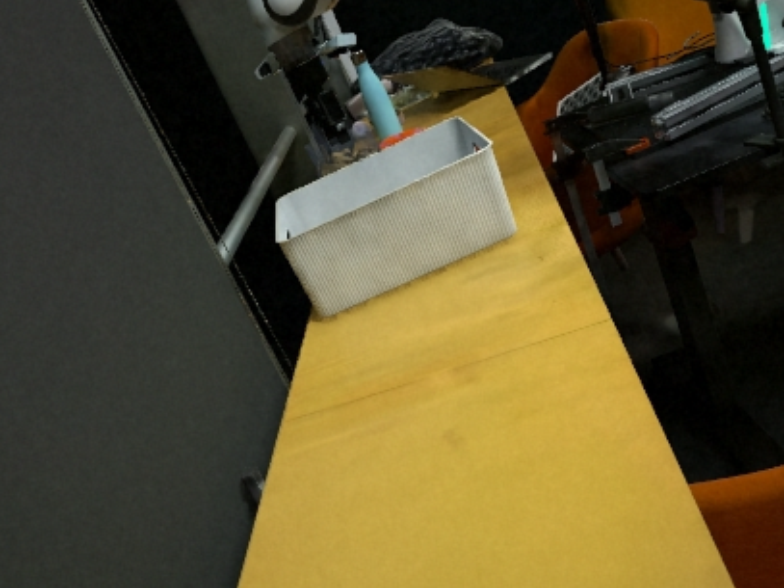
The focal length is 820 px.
the white storage box at (x=376, y=213) real width ... 37cm.
which farther the light blue water bottle at (x=374, y=93) vs the white storage box at (x=376, y=213) ... The light blue water bottle.
camera range to the laptop ... 228cm.
